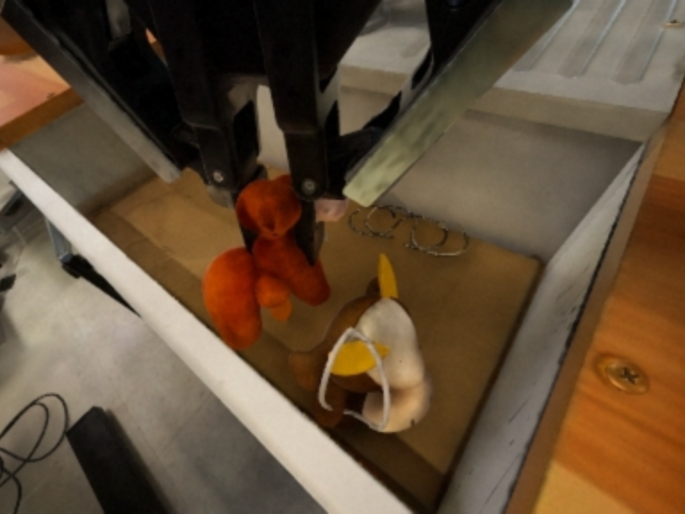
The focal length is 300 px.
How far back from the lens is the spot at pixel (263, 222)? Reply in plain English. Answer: The scene depth at the spot at pixel (263, 222) is 106 mm.
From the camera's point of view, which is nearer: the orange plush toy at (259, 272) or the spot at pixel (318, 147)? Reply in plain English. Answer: For the orange plush toy at (259, 272) versus the spot at pixel (318, 147), closer to the camera is the spot at pixel (318, 147).
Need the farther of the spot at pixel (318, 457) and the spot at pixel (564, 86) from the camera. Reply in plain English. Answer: In this photo, of the spot at pixel (318, 457) and the spot at pixel (564, 86), the more distant one is the spot at pixel (564, 86).
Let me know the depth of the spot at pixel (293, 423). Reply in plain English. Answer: The camera sees the spot at pixel (293, 423) at a depth of 80 mm.
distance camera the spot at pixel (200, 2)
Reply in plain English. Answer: The range from the camera to the spot at pixel (200, 2) is 66 mm.
